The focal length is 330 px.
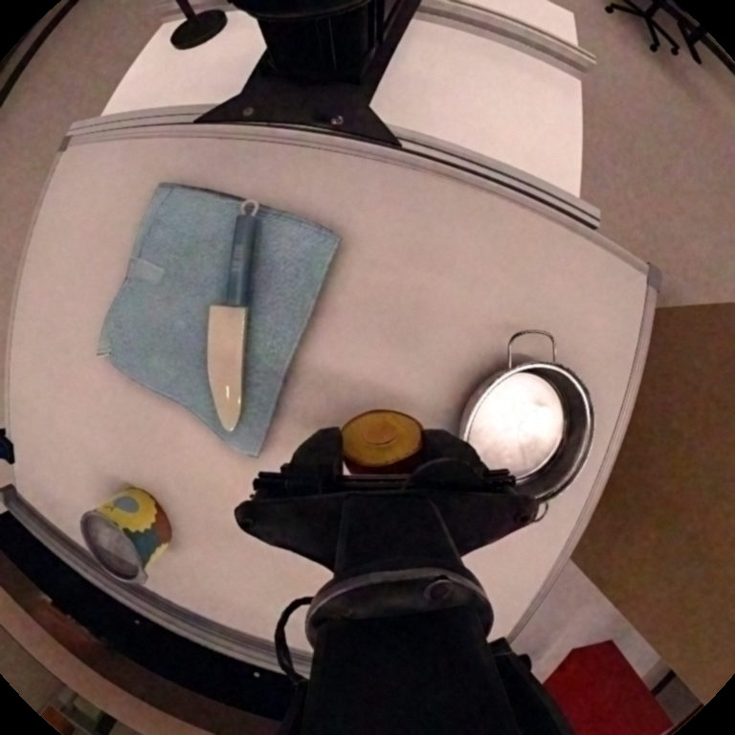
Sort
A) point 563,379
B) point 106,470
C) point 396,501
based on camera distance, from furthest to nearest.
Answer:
1. point 106,470
2. point 563,379
3. point 396,501

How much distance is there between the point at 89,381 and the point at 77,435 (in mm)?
60

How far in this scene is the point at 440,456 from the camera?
0.12 metres

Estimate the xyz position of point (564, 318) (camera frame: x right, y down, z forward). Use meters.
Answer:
(0.142, -0.036, 0.207)

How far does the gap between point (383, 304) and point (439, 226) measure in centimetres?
6.7

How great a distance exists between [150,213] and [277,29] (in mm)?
163

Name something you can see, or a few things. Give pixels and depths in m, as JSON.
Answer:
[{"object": "silver pot", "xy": [509, 428], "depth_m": 0.212}, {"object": "patterned can", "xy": [118, 543], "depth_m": 0.178}, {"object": "blue handled utensil", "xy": [229, 409], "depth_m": 0.202}]

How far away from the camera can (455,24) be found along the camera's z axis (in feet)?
0.69

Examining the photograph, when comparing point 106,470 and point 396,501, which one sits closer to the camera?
point 396,501

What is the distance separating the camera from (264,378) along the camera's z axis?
20.4cm

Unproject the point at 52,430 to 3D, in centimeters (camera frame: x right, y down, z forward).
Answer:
(-32.0, 6.4, 22.1)

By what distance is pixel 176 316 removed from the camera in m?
0.20

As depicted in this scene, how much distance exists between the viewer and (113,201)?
0.20 m

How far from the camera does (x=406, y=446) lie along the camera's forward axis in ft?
0.47

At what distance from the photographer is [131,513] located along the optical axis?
190 millimetres

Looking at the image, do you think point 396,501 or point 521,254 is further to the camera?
point 521,254

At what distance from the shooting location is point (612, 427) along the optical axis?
21.3 cm

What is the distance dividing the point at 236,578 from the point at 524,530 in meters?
0.24
